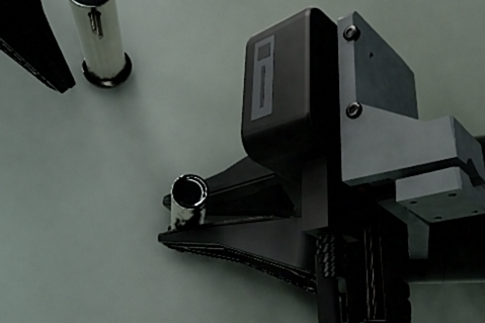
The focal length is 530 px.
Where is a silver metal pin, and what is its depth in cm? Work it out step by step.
Position in the image: (188, 197)
Edge pixels: (171, 201), (206, 205)
Apparent span = √((206 - 171)² + (205 - 201)²) = 35 px
True span ≈ 1.3 cm
Distance = focal length × true span / apparent span = 530 × 1.3 / 35 = 19.7 cm
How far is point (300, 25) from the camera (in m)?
0.142
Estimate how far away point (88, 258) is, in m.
0.244
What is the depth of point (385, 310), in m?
0.171
